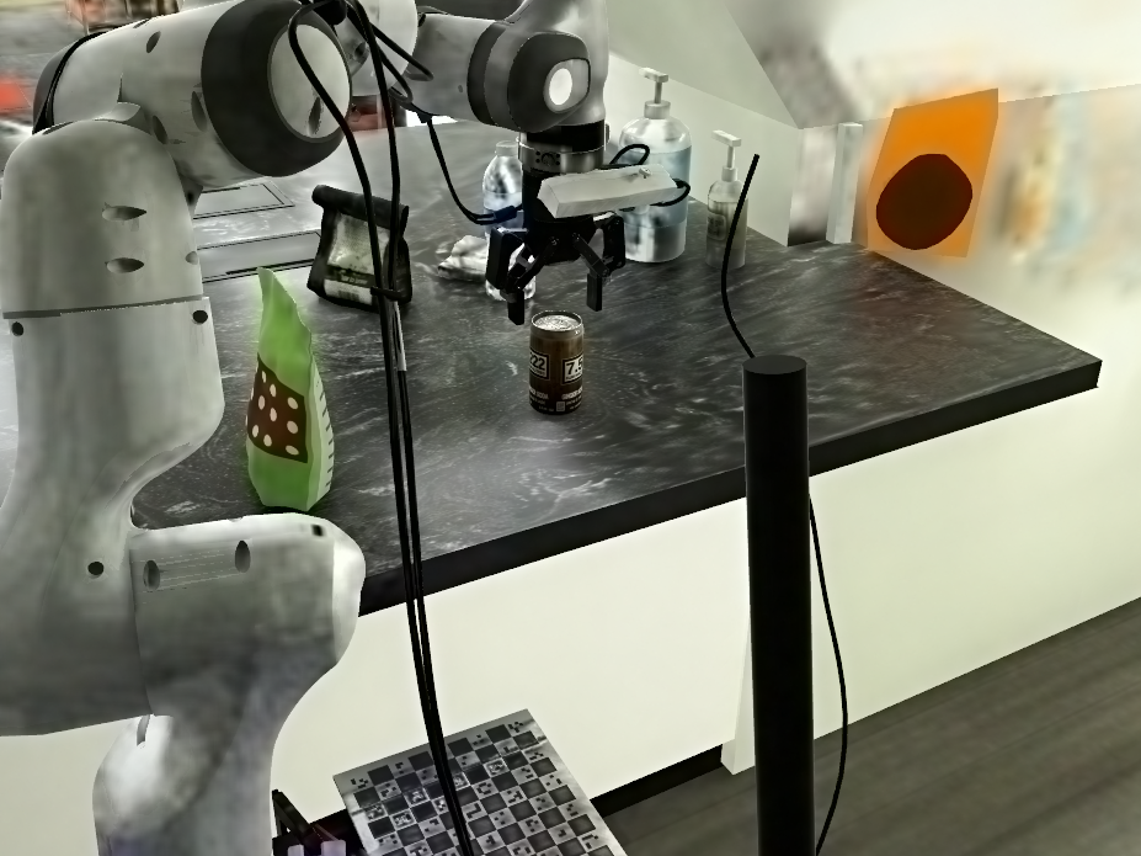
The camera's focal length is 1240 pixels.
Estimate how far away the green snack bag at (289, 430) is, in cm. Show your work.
Actual span ≈ 20.5 cm
Edge pixels: (289, 294), (289, 507)
Span in pixels = 507 - 294 = 213 px
Depth = focal length · actual span / span in pixels = 1240 · 20.5 / 213 = 119.3 cm
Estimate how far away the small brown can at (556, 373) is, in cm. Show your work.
Actual span ≈ 11.5 cm
Edge pixels: (556, 310), (556, 415)
Span in pixels = 415 - 310 = 105 px
Depth = focal length · actual span / span in pixels = 1240 · 11.5 / 105 = 135.8 cm
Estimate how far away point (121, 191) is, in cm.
69.2
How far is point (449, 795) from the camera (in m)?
0.742
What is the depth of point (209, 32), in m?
0.727
